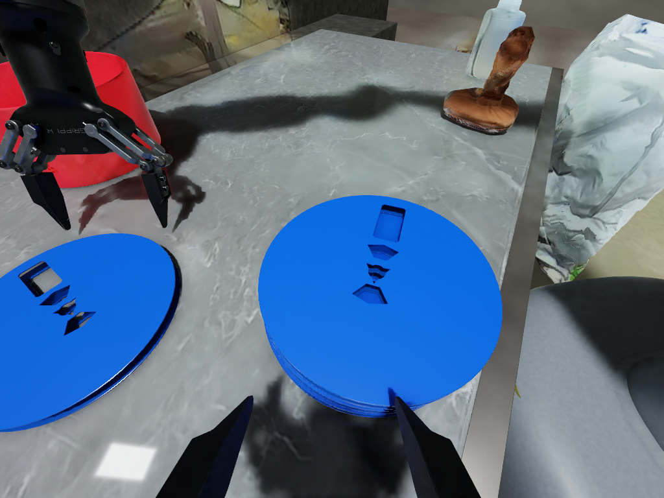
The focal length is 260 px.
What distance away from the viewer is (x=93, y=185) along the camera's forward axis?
0.36 m

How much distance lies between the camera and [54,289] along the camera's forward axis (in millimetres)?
245

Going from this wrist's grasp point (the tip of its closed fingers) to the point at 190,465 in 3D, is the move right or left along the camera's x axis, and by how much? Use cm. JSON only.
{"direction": "left", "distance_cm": 4.2}

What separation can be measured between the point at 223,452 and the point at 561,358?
470 millimetres

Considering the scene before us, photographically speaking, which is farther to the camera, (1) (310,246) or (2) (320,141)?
(2) (320,141)

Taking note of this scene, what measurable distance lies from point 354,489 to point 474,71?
757 millimetres

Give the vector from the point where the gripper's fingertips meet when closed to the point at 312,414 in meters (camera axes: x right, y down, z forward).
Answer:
(-0.010, 0.047, 0.060)

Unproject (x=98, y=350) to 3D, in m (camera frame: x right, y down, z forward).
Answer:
(-0.186, 0.081, 0.210)

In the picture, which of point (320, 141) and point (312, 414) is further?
point (320, 141)

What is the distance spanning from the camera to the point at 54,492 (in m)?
0.17

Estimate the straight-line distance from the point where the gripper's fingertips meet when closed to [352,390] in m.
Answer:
0.02

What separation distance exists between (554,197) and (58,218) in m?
0.92

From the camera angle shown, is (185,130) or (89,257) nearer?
(89,257)

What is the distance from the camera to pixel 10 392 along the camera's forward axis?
192 mm

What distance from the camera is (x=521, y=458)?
332mm

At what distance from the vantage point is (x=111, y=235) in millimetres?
287

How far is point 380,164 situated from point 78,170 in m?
0.40

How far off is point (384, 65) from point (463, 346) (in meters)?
0.71

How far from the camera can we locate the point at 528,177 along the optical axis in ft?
1.22

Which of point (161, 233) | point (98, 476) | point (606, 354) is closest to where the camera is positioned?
point (98, 476)

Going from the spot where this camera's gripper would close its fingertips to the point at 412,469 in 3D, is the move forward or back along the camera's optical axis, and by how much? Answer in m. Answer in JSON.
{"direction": "back", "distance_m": 0.034}

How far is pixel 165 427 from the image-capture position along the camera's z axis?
18.9 cm

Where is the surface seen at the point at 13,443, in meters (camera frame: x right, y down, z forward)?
(-0.220, 0.135, 0.183)

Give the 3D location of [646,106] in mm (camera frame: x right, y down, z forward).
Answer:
(582, -265, 490)

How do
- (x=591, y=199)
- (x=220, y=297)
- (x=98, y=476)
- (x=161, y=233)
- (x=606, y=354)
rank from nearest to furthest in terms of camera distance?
(x=98, y=476)
(x=220, y=297)
(x=161, y=233)
(x=606, y=354)
(x=591, y=199)

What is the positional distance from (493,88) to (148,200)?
536 mm

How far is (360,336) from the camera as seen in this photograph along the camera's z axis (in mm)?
170
